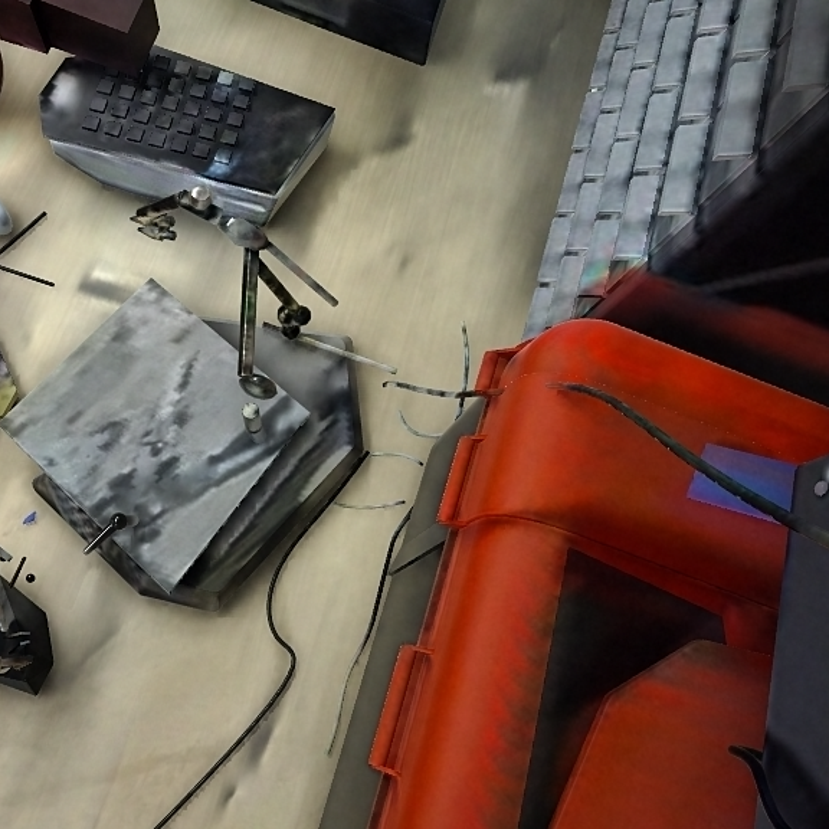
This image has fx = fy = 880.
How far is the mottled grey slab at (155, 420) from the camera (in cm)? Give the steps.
True size ~ 14.6 cm
Edge pixels: (79, 346), (240, 504)
Size in the image = sqrt((240 - 79)**2 + (504 - 346)**2) = 226 px
Distance from the camera = focal length * true size / size in the image = 880 * 14.6 / 226 = 56.8 cm
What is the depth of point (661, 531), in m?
0.398
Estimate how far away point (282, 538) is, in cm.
57.9
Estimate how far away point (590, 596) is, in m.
0.384
